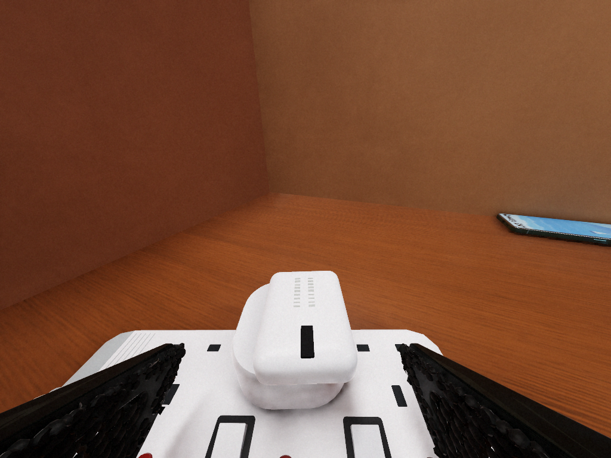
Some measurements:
**The charger located at (314,336) to the phone located at (568,231), how far?**
about 40.3 cm

**Work out whether the charger located at (314,336) or the phone located at (568,231) is the more distant one.**
the phone

**I want to know how far the point at (151,3) is from the camera.**
about 24.3 cm

**What's the distance between the point at (530,129) and the point at (588,111)?**
about 5.3 cm

**What is the true 3D distance from the point at (349,257) to the point at (117,323)?**
about 23.0 cm

**Judging from the image, how far is the point at (151,3) from the point at (432,212)?**
about 51.7 cm

**What's the front-to-back distance from the point at (394,354) to the point at (432,212), relative to the camera?**
about 26.2 cm

**What is the distance between the camera and the point at (117,323)?**
about 16.3 cm

